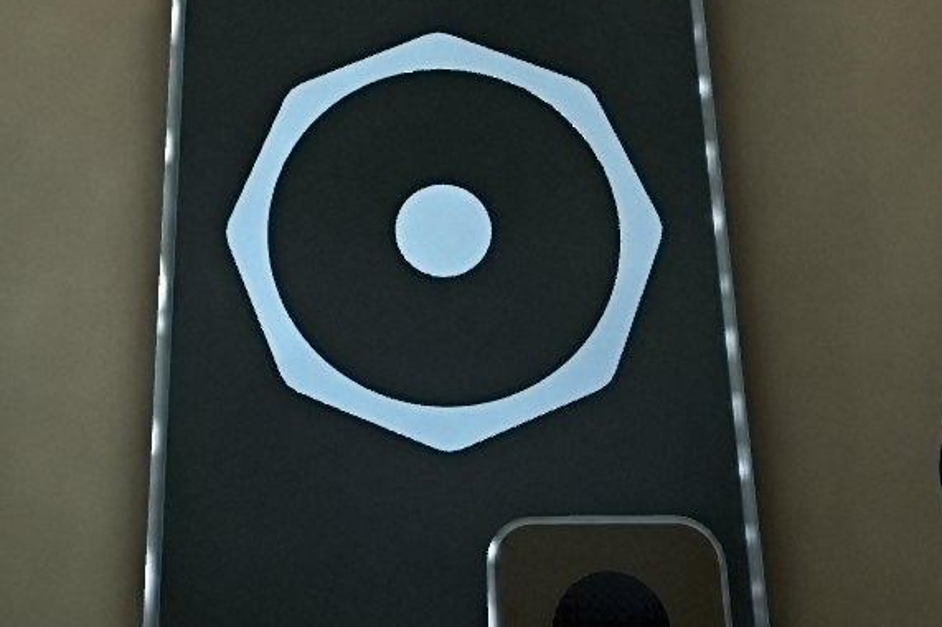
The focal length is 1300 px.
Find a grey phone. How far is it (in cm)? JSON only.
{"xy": [505, 45], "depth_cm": 17.9}
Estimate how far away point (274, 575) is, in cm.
15.6
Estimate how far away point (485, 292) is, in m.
0.17
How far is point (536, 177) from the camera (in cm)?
17.2
